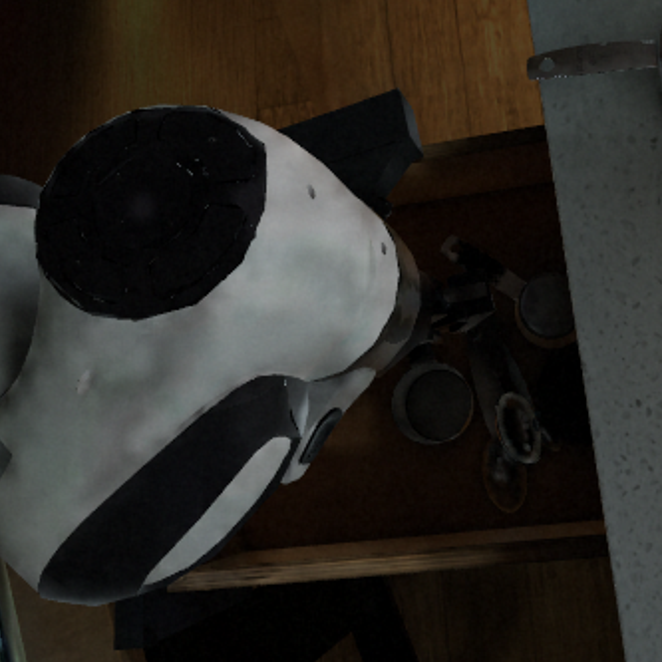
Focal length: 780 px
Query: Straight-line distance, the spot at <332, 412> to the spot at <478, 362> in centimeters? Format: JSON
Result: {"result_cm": 22.7}
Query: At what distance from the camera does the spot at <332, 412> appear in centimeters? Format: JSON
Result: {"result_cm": 36.5}
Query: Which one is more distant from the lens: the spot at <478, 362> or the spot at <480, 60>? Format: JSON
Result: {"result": "spot at <480, 60>"}
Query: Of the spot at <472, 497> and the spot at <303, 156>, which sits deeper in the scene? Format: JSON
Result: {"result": "spot at <472, 497>"}
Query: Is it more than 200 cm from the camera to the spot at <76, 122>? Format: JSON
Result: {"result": false}
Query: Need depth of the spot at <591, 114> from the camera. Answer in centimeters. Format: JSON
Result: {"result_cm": 41.5}
